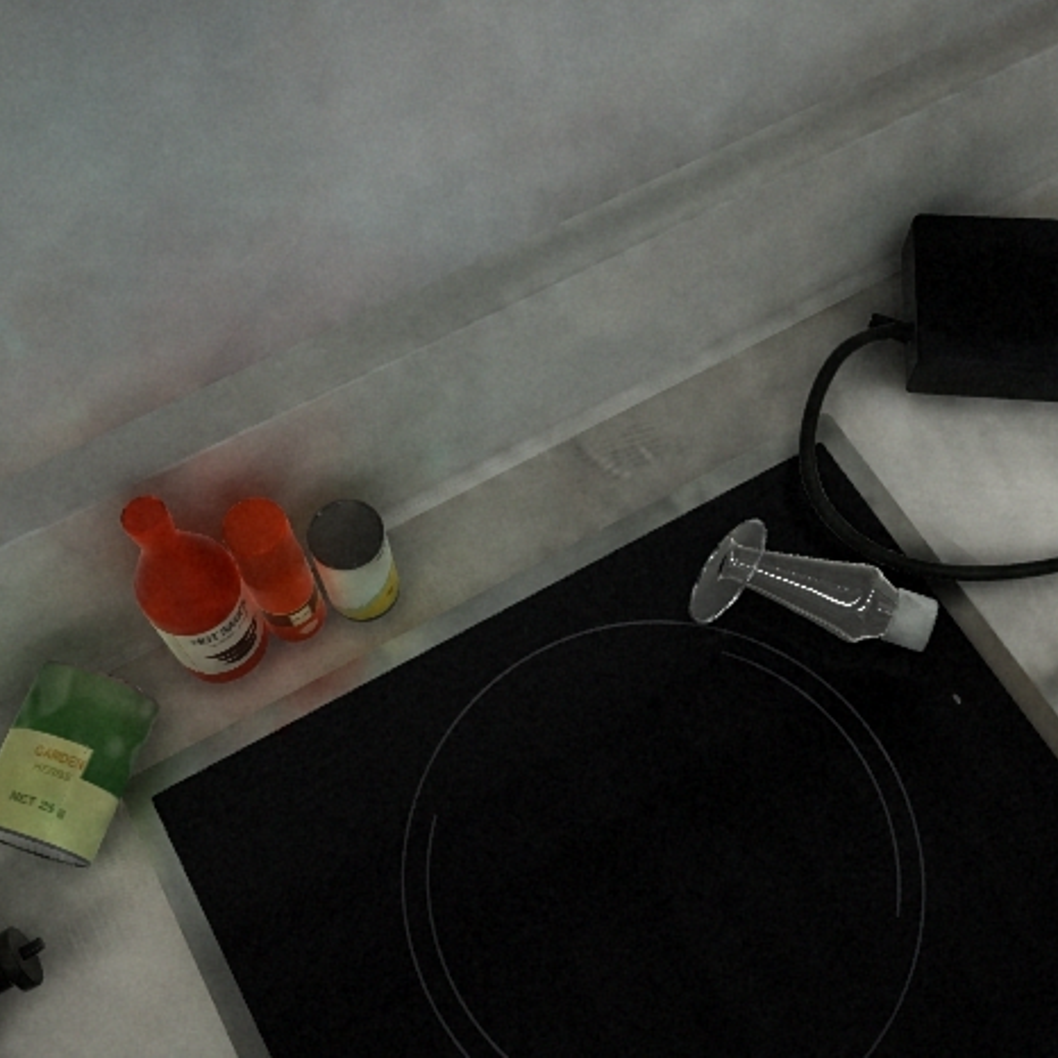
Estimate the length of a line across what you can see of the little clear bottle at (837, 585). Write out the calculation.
Actual size ≈ 8.1 cm
Opposite edges: (701, 568), (923, 596)
Apparent size = √((923 - 701)² + (596 - 568)²) = 224 px
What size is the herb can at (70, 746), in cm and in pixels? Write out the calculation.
Actual size ≈ 6.6 cm
Opposite edges: (24, 851), (104, 672)
Apparent size = √((104 - 24)² + (851 - 672)²) = 196 px
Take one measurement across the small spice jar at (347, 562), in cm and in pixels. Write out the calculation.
Actual size ≈ 2.5 cm
Opposite edges: (320, 574), (387, 547)
Apparent size = √((387 - 320)² + (574 - 547)²) = 72 px
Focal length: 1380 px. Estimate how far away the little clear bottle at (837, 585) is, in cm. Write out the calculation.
Depth = focal length × actual size / apparent size = 1380 × 8.1 / 224 = 49.9 cm
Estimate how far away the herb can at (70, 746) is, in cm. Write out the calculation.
Depth = focal length × actual size / apparent size = 1380 × 6.6 / 196 = 46.5 cm
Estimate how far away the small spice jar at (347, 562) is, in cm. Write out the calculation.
Depth = focal length × actual size / apparent size = 1380 × 2.5 / 72 = 47.9 cm
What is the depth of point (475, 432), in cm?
51.6
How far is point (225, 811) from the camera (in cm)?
47.6
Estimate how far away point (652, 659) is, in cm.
50.5
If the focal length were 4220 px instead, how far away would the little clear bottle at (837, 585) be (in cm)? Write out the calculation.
Depth = focal length × actual size / apparent size = 4220 × 8.1 / 224 = 152.6 cm
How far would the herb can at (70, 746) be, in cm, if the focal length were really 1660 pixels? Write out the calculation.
Depth = focal length × actual size / apparent size = 1660 × 6.6 / 196 = 55.9 cm
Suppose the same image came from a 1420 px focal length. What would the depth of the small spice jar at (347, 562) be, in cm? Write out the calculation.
Depth = focal length × actual size / apparent size = 1420 × 2.5 / 72 = 49.3 cm
